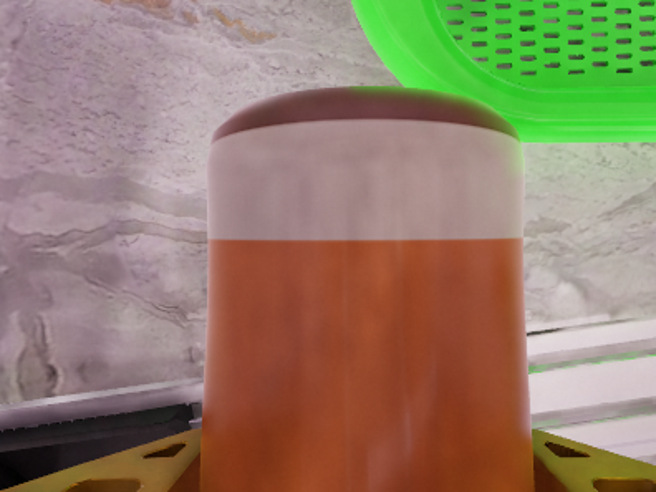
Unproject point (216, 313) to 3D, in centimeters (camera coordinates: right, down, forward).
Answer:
(-1.6, 1.0, 6.6)

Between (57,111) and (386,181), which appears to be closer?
(386,181)

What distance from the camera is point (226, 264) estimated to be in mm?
63

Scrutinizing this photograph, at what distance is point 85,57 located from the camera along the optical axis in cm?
22.4

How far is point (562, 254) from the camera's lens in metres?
0.217

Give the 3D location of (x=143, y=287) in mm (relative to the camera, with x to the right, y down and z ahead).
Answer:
(-92, 20, 228)

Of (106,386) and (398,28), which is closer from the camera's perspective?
(398,28)

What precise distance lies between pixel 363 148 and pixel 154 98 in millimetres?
204

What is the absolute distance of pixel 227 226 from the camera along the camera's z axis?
0.204 feet

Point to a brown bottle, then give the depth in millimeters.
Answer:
(365, 234), 53 millimeters

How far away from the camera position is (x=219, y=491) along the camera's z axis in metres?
0.063

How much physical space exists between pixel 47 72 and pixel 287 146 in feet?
0.755

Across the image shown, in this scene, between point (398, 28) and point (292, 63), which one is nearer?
point (398, 28)

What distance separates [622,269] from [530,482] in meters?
0.194

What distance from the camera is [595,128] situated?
11.9 centimetres

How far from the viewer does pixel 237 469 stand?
0.060 metres

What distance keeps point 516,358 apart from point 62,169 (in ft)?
0.775

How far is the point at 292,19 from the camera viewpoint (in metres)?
0.218
